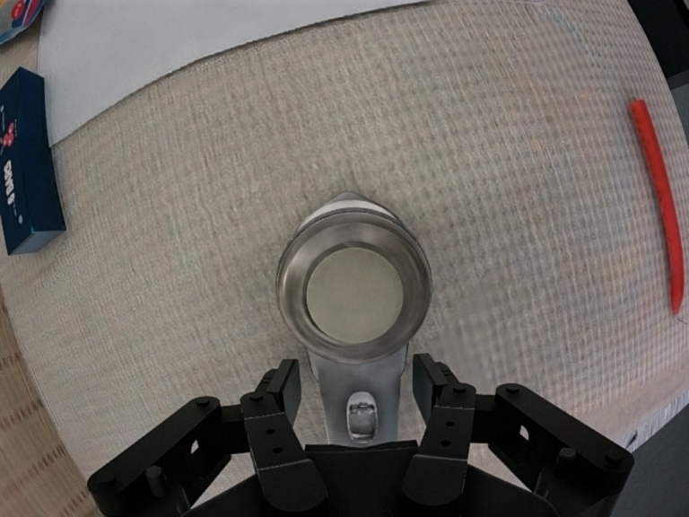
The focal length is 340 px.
The red candle at [670, 221] and pixel [371, 422] are 29cm apart.
The range from the camera to the red candle at [670, 221] is 19cm.
The direct distance between pixel [204, 311] and pixel [363, 187] works out to 13cm.
Relative to the camera, pixel [44, 124] sits at a depth of 19cm.
The z-distance from the camera to pixel [153, 93] is 20cm.
